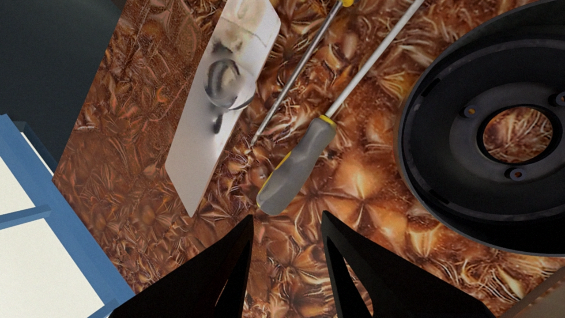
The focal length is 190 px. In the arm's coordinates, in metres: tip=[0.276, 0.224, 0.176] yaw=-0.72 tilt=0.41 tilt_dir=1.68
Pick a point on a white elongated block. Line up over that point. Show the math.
White elongated block: at (235, 75)
Where the gripper would land: (309, 187)
Gap right in the picture ≈ -0.048 m
Gap up in the picture ≈ 0.097 m
Picture right, in the arm's axes = (cos(yaw), sin(yaw)) = (cos(-0.72), sin(-0.72)) = (0.752, -0.659)
Picture up, in the arm's axes = (-sin(yaw), cos(yaw)) = (0.659, 0.752)
Move = gap right × picture right + gap up × picture up = -0.048 × (0.752, -0.659) + 0.097 × (0.659, 0.752) = (0.028, 0.105) m
Goal = tip + move = (0.276, 0.224) + (0.028, 0.105) = (0.304, 0.329) m
Length of the move = √(0.028² + 0.105²) = 0.109 m
Already lined up (within 0.02 m)? 0.109 ≥ 0.02, so no
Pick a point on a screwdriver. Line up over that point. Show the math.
Screwdriver: at (345, 3)
Where the gripper would land: (309, 187)
Gap right in the picture ≈ 0.029 m
Gap up in the picture ≈ 0.158 m
Picture right, in the arm's axes = (cos(yaw), sin(yaw)) = (cos(-0.72), sin(-0.72)) = (0.752, -0.659)
Picture up, in the arm's axes = (-sin(yaw), cos(yaw)) = (0.659, 0.752)
Move = gap right × picture right + gap up × picture up = 0.029 × (0.752, -0.659) + 0.158 × (0.659, 0.752) = (0.126, 0.100) m
Goal = tip + move = (0.276, 0.224) + (0.126, 0.100) = (0.402, 0.324) m
Length of the move = √(0.126² + 0.100²) = 0.161 m
Already lined up (within 0.02 m)? 0.161 ≥ 0.02, so no
